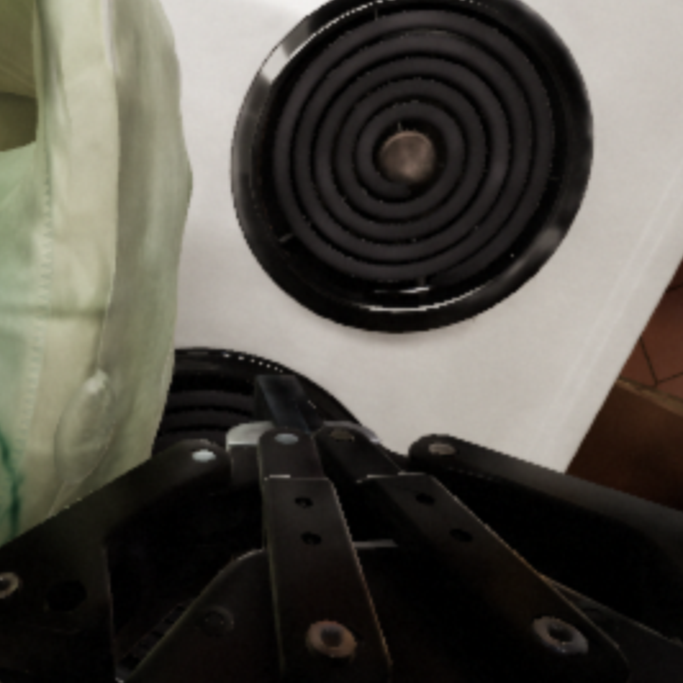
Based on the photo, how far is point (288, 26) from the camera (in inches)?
12.00

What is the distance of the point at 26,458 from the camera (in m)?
0.131

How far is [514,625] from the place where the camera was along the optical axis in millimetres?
75

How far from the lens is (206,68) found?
29.8 centimetres

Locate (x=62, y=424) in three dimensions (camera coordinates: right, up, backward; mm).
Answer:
(-73, -21, -131)

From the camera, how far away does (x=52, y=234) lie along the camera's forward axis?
12.0cm

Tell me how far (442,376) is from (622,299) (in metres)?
0.101

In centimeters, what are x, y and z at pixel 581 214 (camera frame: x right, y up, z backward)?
(11.4, 7.3, -36.7)

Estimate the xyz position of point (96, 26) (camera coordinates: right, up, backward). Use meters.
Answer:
(-0.056, 0.072, -0.113)

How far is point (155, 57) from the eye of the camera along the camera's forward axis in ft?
0.463

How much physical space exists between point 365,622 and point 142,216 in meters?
0.115

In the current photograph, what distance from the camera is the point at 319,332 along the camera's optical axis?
13.68 inches

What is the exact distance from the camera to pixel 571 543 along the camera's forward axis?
0.114 metres

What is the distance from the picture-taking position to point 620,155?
364 mm
